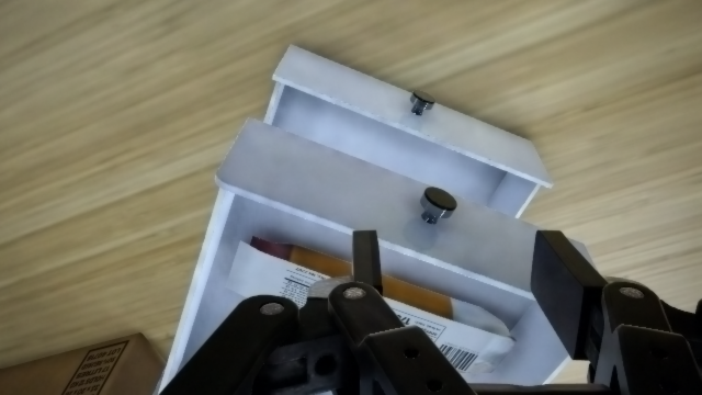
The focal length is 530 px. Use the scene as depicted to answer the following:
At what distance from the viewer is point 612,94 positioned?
0.317 metres

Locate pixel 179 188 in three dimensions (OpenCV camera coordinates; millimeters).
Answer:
(-121, -7, 373)

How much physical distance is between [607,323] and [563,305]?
0.093 feet

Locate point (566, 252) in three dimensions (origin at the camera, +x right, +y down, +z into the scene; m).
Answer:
(0.060, 0.015, 0.146)

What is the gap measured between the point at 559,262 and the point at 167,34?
0.266 meters

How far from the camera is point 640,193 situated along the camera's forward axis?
0.351 m

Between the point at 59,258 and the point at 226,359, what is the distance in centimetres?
37.8

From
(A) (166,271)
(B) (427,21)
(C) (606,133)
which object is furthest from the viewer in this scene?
(A) (166,271)

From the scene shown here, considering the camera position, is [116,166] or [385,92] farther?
[116,166]

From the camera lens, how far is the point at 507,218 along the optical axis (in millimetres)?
234

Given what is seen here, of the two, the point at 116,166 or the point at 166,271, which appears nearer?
the point at 116,166

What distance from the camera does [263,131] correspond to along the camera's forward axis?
0.215 m

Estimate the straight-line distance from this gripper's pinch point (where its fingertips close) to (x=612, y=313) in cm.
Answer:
6.2

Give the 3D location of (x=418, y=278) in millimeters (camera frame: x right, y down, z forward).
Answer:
(32, 39, 254)

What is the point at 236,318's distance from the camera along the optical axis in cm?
11.0

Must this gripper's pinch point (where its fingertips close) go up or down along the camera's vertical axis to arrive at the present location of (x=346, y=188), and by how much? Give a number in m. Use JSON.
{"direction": "up", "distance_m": 0.022}

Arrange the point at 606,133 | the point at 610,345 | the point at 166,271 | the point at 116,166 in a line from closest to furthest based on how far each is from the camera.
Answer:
the point at 610,345 < the point at 606,133 < the point at 116,166 < the point at 166,271

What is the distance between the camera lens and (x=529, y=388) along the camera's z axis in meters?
0.095

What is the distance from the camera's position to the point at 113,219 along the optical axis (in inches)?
15.40

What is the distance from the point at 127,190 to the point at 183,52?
116mm

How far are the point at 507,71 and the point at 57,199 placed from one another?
324 millimetres

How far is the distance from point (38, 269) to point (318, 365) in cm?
38.8

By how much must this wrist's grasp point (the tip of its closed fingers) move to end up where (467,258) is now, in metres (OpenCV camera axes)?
(0.011, 0.004, 0.026)

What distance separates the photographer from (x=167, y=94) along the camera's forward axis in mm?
336

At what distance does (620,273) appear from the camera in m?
0.387

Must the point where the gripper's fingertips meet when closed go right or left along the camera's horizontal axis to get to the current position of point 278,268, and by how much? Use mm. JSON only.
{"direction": "left", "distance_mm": 64}

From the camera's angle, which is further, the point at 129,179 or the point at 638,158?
the point at 129,179
